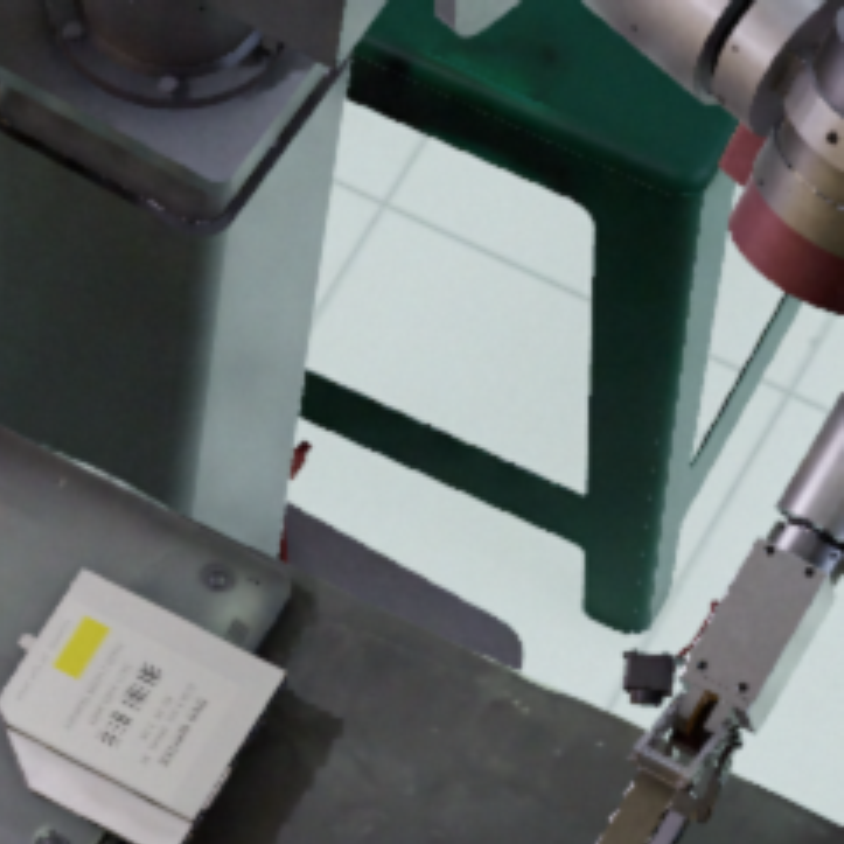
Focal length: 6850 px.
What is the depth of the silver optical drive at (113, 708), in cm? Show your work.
Physical size ≈ 12.5 cm
Opposite edges: (23, 661), (231, 770)
Size in the image = √((231 - 23)² + (770 - 661)²) = 235 px
Depth = focal length · physical size / size in the image = 6850 · 12.5 / 235 = 364.4 cm
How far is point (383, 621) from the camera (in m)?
3.689
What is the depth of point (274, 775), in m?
3.647
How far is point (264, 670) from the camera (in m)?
3.636
